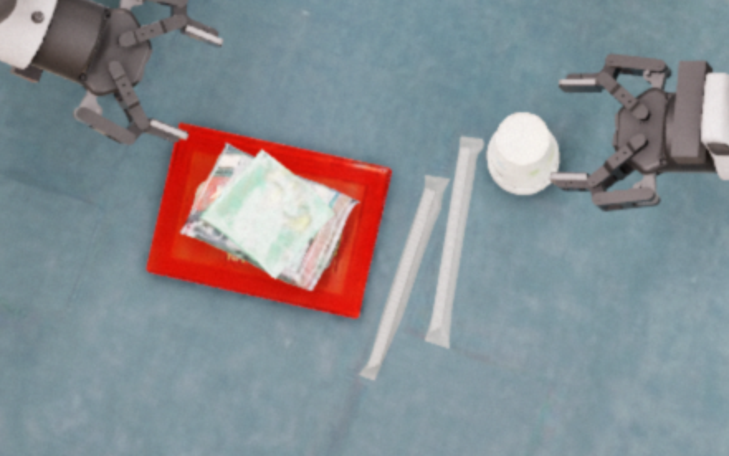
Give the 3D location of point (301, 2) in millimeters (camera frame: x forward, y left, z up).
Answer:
(2550, 65, 232)

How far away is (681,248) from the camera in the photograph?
8.129 ft

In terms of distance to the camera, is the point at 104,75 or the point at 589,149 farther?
the point at 589,149

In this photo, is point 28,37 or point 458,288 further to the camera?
point 458,288

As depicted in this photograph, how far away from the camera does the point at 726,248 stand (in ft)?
8.119

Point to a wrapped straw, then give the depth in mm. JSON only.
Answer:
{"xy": [455, 228], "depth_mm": 2487}

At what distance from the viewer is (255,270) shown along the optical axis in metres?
2.492

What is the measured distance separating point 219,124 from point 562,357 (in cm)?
42.4

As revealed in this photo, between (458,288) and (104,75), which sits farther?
(458,288)

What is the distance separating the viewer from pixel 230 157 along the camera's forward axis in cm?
248.3

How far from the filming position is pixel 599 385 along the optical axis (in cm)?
245.9

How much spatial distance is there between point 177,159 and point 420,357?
1.048ft

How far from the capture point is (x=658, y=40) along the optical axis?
251.7 centimetres

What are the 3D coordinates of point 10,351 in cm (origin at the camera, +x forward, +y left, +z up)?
(250.5, 35.8, -12.4)

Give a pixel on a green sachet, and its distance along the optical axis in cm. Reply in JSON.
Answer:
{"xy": [270, 209], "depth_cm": 246.1}

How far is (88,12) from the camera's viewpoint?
2.231 meters

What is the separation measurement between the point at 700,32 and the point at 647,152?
0.865 feet

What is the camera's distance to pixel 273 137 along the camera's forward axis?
8.289 feet

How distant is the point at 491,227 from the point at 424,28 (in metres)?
0.218
